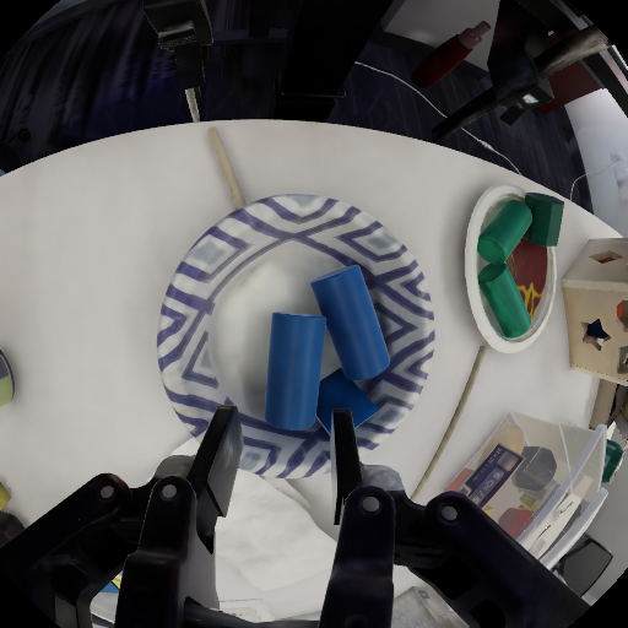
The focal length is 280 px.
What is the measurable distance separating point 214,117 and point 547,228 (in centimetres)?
103.9

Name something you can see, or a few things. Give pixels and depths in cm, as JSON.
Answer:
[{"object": "green block", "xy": [542, 234], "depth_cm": 17.6}, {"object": "blue cylinder block", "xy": [297, 367], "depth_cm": 13.4}, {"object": "thin stick", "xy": [470, 384], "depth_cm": 20.6}]

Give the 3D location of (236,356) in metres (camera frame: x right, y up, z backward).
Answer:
(-0.044, -0.024, -0.151)

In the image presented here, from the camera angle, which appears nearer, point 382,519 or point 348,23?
point 382,519

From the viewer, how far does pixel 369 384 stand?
0.17 meters

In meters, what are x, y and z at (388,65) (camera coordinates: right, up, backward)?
(0.344, 1.151, -0.892)

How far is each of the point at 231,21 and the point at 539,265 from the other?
1.48 metres

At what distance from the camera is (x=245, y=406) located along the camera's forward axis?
5.88 inches

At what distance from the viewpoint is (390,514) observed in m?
0.05

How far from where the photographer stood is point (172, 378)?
10.7 centimetres

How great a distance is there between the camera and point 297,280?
0.16 metres

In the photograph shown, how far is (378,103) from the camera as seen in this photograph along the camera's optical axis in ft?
2.98

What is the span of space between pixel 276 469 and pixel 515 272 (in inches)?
9.38

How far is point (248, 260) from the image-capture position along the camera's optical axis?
0.14 metres

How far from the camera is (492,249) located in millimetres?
176

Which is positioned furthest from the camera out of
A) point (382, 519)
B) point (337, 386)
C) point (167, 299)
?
point (337, 386)

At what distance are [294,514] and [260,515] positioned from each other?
0.03 m

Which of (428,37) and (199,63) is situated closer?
(199,63)
